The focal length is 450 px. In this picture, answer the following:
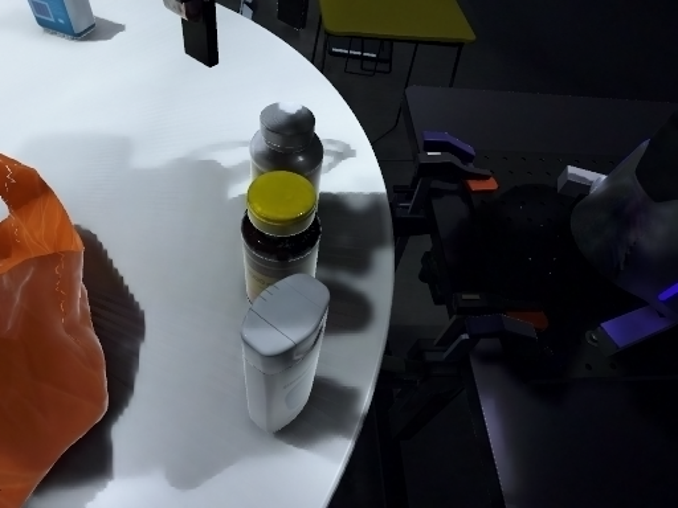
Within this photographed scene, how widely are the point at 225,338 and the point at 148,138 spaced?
23.0cm

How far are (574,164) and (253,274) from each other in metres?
0.490

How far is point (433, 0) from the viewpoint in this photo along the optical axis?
1349mm

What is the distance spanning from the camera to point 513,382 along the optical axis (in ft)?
1.369

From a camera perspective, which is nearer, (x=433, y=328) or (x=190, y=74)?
(x=190, y=74)

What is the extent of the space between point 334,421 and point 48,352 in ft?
0.555

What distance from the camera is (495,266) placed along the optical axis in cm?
47.7

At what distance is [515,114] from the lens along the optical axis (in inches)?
25.95

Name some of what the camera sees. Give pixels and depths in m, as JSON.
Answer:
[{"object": "yellow furniture", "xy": [437, 13], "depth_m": 1.305}]

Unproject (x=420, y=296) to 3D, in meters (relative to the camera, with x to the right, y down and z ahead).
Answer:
(0.292, 0.154, 1.606)

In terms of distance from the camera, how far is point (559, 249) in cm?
50.1

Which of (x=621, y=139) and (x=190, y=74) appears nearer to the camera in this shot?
(x=190, y=74)

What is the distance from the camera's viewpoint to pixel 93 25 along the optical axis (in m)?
0.523

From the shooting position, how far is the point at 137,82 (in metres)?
0.480

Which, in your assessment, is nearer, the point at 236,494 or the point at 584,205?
the point at 236,494

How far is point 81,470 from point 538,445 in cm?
34.8

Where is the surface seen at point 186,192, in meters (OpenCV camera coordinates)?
(-0.134, -0.054, 0.393)

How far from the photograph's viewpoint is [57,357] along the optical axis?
0.799 feet
